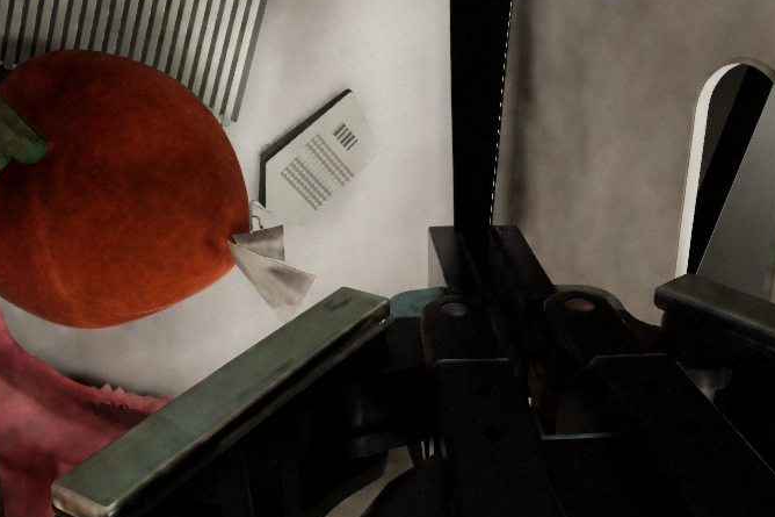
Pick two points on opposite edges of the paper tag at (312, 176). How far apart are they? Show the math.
Physical size ≈ 3.0 cm
Edges: (282, 137), (330, 200)
Apparent size = √((330 - 282)² + (200 - 137)²) = 79 px
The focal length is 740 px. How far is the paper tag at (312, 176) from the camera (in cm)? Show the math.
Depth = focal length × physical size / apparent size = 740 × 3.0 / 79 = 28.1 cm
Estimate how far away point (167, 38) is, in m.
0.239
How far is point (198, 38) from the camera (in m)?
0.242
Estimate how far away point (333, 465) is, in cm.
12.5
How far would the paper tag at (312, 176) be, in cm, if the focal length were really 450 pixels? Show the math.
Depth = focal length × physical size / apparent size = 450 × 3.0 / 79 = 17.1 cm
